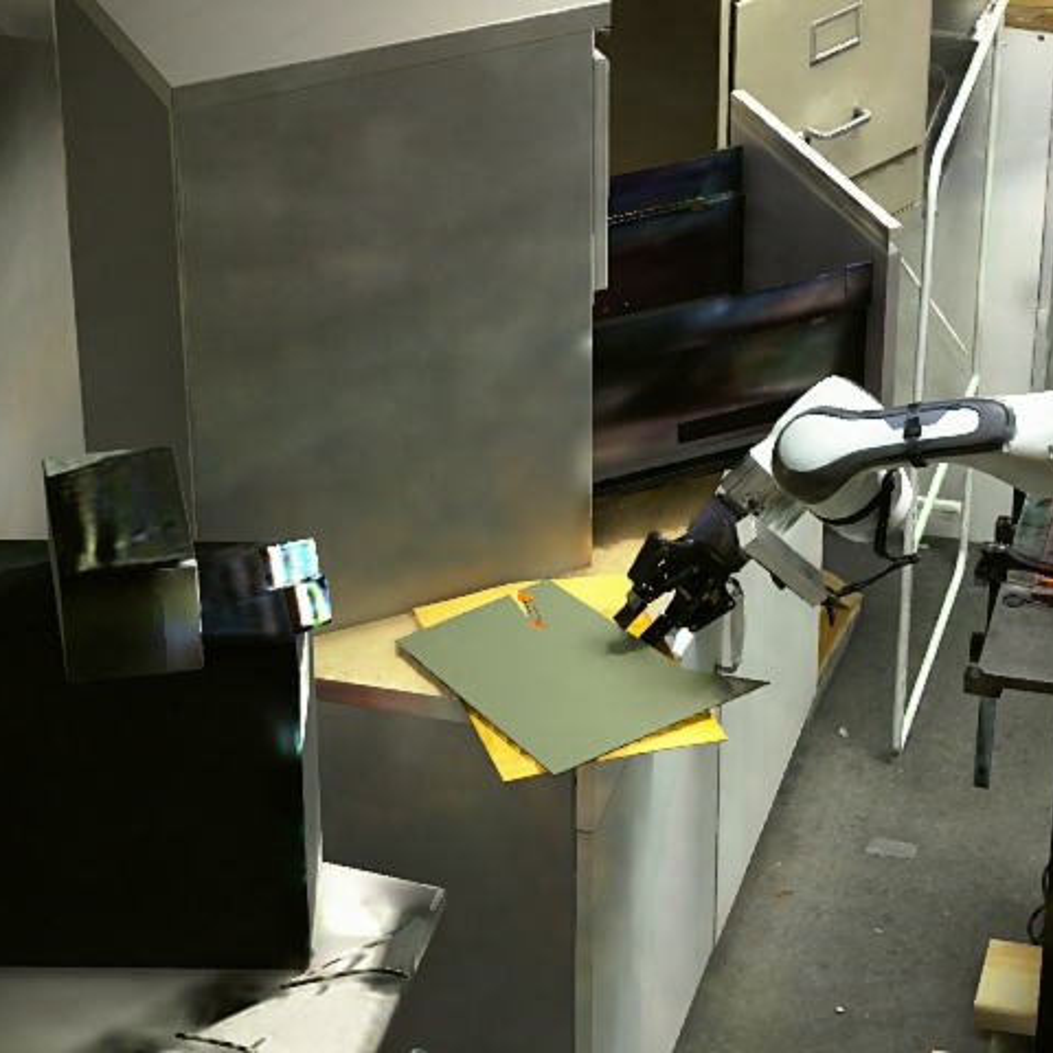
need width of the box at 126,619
0.13 m
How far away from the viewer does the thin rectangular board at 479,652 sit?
4.24 m
